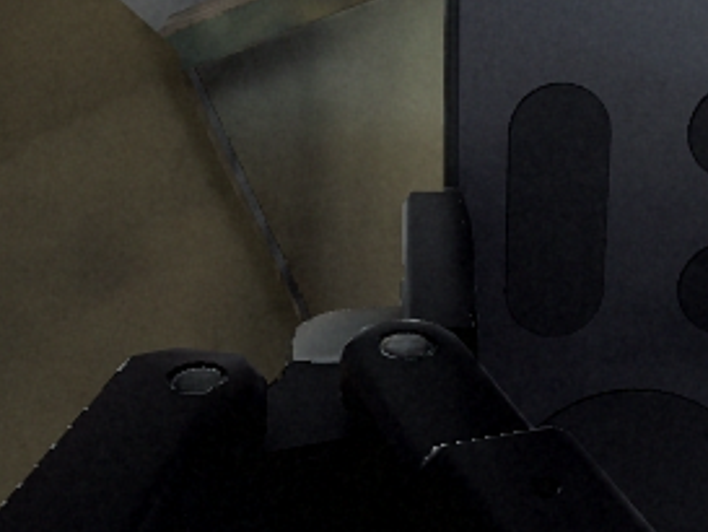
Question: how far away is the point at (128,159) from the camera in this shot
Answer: 0.227 meters

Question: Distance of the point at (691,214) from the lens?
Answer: 0.167 meters

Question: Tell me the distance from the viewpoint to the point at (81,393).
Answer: 0.234 meters

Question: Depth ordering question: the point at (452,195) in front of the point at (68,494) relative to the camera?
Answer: no

